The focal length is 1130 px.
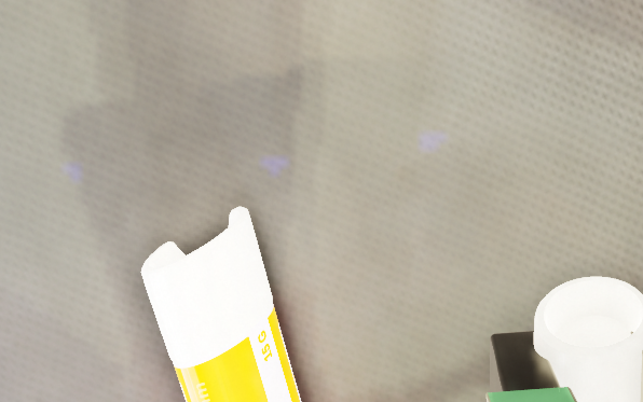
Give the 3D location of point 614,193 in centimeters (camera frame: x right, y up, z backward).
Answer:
(5.3, 0.1, -20.1)

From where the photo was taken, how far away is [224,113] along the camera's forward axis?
195 millimetres

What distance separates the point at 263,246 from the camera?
202 mm

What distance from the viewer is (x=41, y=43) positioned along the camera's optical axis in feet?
0.627

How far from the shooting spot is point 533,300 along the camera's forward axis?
0.208 metres

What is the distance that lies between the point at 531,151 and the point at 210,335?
65 mm

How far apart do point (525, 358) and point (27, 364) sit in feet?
0.317

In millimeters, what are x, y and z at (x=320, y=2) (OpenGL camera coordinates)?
(0, 33, -191)

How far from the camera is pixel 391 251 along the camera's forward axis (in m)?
0.204

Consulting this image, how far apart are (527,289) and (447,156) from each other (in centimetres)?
3.0

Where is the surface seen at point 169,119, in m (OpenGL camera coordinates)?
(-0.026, 0.014, -0.195)

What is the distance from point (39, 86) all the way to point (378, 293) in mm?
69

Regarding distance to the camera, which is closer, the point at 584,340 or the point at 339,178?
the point at 584,340

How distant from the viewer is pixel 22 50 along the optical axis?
0.628 feet

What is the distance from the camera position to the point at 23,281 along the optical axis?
203mm

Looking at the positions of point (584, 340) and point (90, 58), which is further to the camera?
point (90, 58)

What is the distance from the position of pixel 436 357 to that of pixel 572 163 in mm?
44

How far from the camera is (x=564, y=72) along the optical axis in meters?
0.195

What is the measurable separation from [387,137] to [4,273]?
2.81 inches

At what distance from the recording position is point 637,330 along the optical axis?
15.6 centimetres

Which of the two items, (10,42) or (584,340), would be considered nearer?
(584,340)
